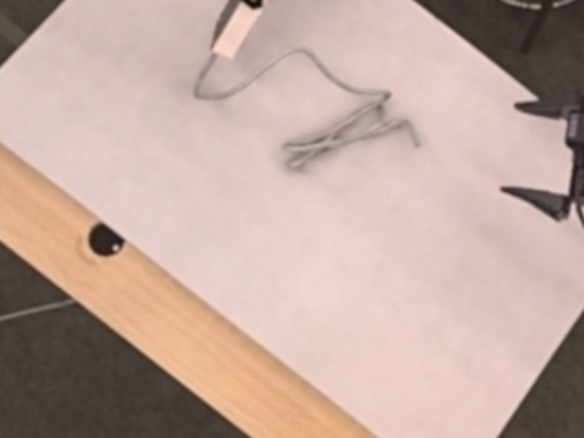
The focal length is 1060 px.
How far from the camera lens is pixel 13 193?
55.20 inches

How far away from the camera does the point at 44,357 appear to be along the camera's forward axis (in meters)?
1.978

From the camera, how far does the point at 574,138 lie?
112.0 cm

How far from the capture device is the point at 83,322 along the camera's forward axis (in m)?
1.993

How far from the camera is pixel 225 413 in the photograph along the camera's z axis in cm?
136.6

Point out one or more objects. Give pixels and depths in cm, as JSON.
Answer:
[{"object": "power strip", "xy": [223, 45], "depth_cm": 132.2}, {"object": "grey power cord", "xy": [317, 150], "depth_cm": 139.3}]

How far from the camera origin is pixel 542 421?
2.007m

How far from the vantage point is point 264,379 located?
137.7cm

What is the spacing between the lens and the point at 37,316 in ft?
6.530
